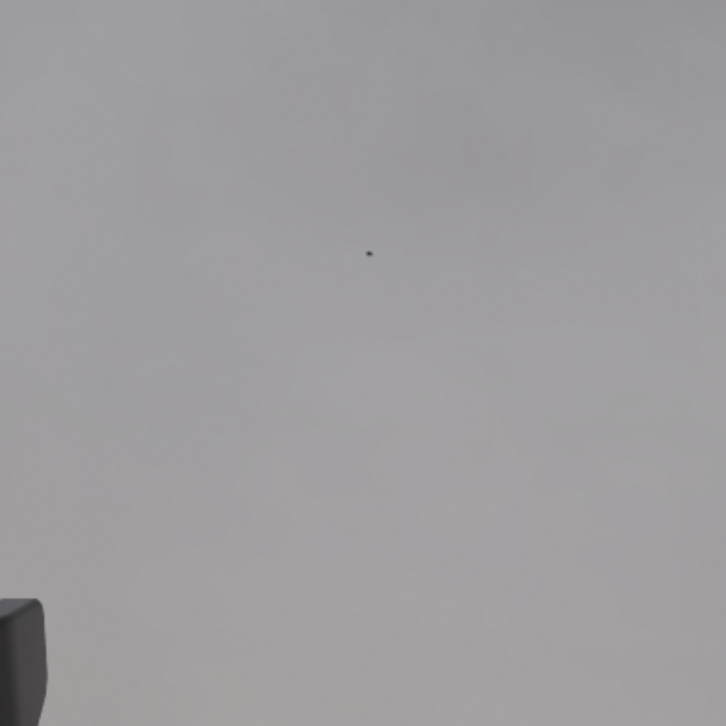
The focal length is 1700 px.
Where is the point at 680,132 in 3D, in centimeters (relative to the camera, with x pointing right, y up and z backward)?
(6.4, 4.6, -34.0)

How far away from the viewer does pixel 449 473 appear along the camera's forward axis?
0.405 m

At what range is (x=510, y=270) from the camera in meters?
0.374

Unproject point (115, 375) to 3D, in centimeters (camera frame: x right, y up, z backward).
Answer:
(-6.6, -0.3, -45.4)

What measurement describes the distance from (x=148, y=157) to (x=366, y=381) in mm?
78

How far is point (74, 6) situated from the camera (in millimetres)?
414

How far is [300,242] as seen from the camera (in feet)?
1.323

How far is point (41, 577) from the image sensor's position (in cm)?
50.3

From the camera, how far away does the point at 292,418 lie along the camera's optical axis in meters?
0.425

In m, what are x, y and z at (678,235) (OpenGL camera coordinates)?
(0.065, 0.026, -0.349)

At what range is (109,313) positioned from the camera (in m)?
0.447

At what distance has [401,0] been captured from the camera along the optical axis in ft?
1.191

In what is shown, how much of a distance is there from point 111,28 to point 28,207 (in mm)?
62

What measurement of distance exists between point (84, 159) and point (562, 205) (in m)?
0.135

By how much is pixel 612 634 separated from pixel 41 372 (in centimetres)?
17.4

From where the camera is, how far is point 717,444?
36.2cm
